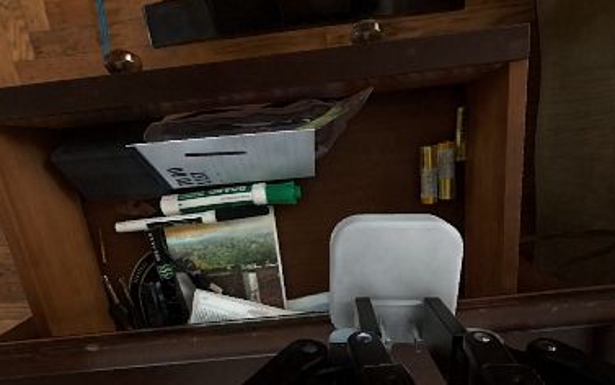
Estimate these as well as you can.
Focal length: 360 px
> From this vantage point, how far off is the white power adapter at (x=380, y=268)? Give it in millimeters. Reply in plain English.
About 156mm from the camera.
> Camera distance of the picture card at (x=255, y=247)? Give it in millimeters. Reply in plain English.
Roughly 329mm from the viewpoint.
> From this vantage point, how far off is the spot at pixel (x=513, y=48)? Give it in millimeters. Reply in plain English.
Approximately 230mm.
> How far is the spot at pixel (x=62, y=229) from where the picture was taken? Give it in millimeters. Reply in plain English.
I'd say 313mm.
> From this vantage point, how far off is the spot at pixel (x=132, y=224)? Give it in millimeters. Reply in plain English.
About 320mm.
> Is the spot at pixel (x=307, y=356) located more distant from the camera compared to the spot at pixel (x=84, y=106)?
nope
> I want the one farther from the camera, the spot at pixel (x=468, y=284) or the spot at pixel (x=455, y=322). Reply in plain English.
The spot at pixel (x=468, y=284), I'd say.
